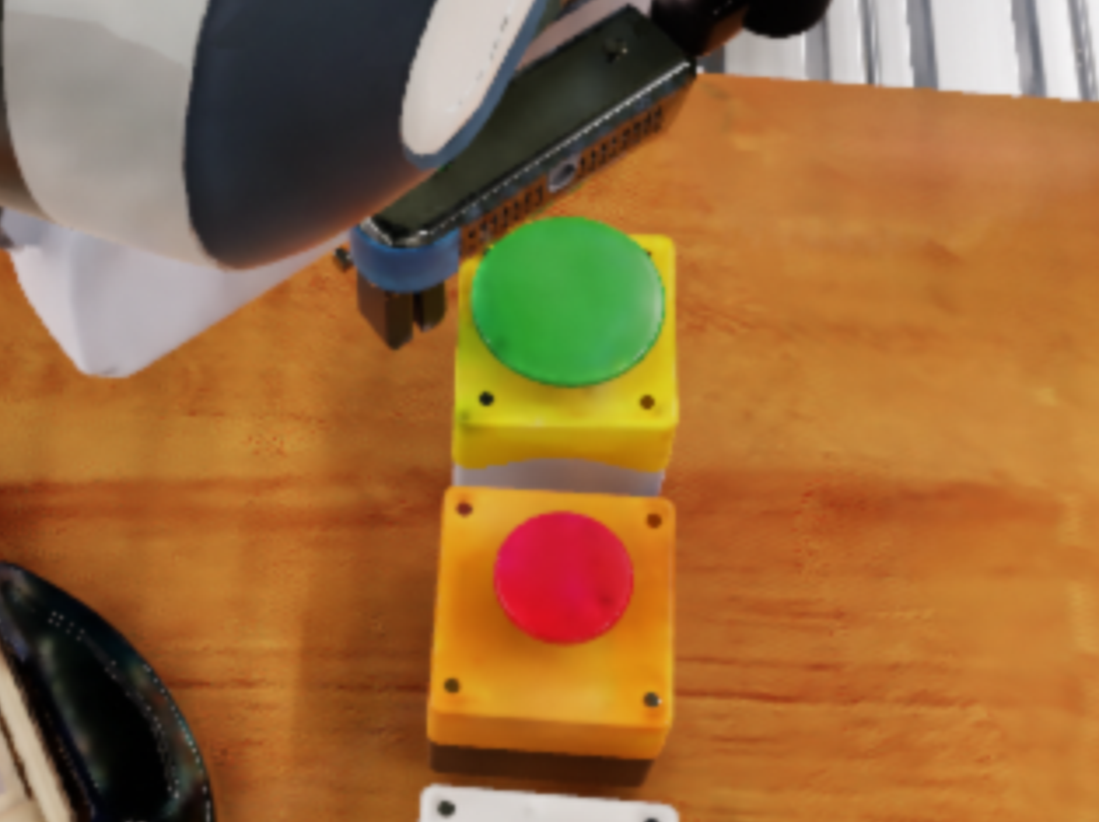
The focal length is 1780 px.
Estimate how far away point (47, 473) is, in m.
0.632
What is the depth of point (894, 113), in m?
0.675
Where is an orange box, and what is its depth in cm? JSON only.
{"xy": [554, 662], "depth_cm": 52.0}
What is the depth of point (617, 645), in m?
0.521
